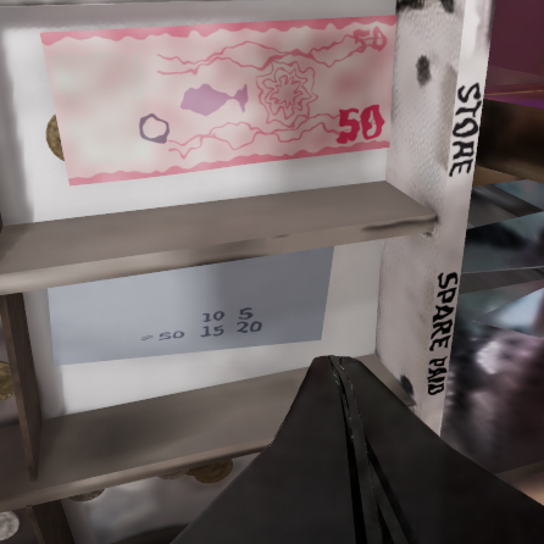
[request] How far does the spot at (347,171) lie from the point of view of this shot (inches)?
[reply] 12.2
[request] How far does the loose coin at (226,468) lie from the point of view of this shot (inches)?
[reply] 14.7
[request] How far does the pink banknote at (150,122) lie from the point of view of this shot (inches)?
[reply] 10.4
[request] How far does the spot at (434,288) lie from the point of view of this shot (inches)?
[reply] 11.2
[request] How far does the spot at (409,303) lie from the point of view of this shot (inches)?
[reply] 12.3
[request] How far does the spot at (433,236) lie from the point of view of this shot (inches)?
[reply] 10.9
